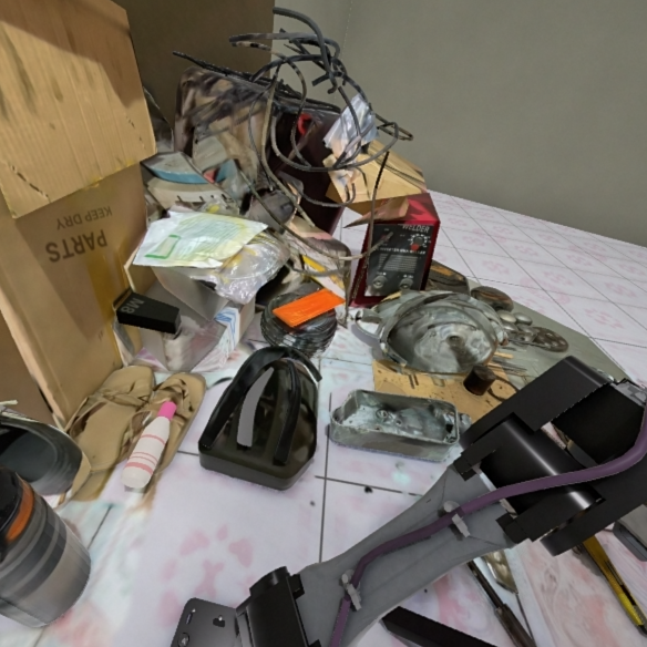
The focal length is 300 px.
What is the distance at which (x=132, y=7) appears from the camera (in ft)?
1.907

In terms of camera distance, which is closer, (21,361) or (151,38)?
(21,361)

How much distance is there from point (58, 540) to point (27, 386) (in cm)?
26.7

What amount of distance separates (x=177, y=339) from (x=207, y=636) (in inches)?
16.54

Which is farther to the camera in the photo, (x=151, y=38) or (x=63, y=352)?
(x=151, y=38)

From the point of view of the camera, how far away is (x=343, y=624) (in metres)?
0.255

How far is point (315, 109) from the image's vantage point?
2.234 ft

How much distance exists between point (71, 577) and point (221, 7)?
1.253 metres

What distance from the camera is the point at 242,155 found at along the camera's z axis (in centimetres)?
60.7

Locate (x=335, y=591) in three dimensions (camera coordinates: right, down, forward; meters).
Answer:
(0.006, 0.222, 0.273)

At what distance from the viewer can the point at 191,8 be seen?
691 mm

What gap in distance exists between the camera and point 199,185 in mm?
641

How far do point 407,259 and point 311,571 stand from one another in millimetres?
699

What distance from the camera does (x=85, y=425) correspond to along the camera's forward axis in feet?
1.601

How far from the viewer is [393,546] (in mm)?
259

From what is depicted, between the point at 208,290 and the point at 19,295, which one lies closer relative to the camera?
the point at 19,295

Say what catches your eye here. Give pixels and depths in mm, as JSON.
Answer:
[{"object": "black-grey cylindrical container", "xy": [42, 558], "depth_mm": 288}, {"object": "tan sandals", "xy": [120, 404], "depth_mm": 528}]

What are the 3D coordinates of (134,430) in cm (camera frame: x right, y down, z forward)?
(-33.1, 17.8, 50.4)
